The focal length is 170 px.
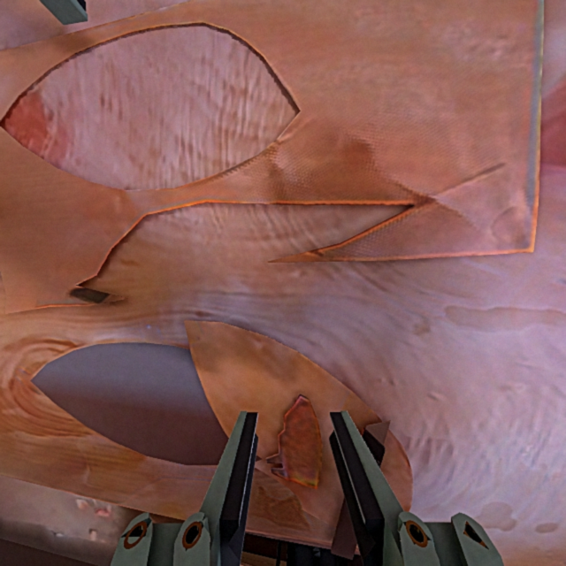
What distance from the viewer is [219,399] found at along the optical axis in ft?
0.543

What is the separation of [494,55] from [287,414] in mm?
316

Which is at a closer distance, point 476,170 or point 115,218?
point 476,170

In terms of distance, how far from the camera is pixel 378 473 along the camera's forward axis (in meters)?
0.078

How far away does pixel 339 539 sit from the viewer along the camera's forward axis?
16.8cm

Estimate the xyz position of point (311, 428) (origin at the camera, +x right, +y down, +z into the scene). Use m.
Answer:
(0.027, 0.136, 0.155)

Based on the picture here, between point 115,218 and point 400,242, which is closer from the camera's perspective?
point 400,242

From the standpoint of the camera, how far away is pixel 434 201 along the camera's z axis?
12.5 cm

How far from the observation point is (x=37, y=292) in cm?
17.7

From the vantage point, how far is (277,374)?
6.05 inches

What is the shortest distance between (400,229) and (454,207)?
0.129ft

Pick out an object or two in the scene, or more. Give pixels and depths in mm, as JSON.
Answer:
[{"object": "orange sheet", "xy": [385, 118], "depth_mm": 125}, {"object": "reddish brown scrap", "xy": [305, 453], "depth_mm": 160}]

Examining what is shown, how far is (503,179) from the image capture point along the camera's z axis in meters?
0.118

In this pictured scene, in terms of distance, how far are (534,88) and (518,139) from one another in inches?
1.26

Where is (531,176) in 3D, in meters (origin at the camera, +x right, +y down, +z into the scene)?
(0.174, -0.075, 0.116)

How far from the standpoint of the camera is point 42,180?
166mm

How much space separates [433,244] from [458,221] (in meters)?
0.023

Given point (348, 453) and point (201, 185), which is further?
point (201, 185)
